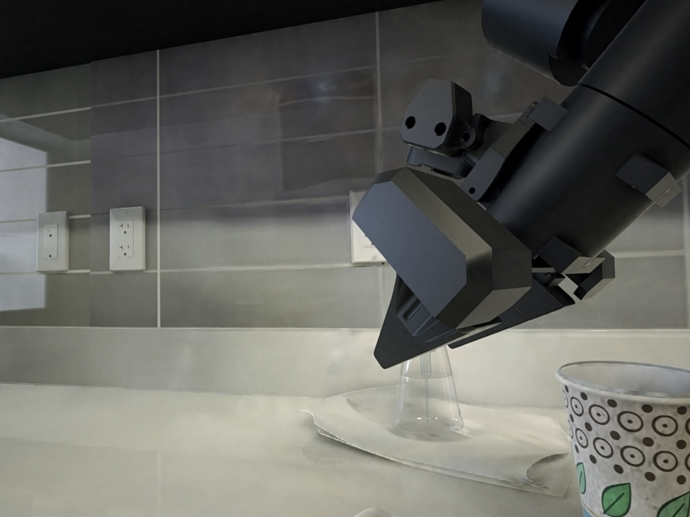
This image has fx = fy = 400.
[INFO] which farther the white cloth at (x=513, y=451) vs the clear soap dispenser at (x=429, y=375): the clear soap dispenser
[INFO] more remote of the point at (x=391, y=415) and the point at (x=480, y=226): the point at (x=391, y=415)
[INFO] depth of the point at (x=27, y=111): 0.78 m
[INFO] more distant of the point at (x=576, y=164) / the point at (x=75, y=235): the point at (x=75, y=235)
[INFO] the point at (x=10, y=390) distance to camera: 0.69 m
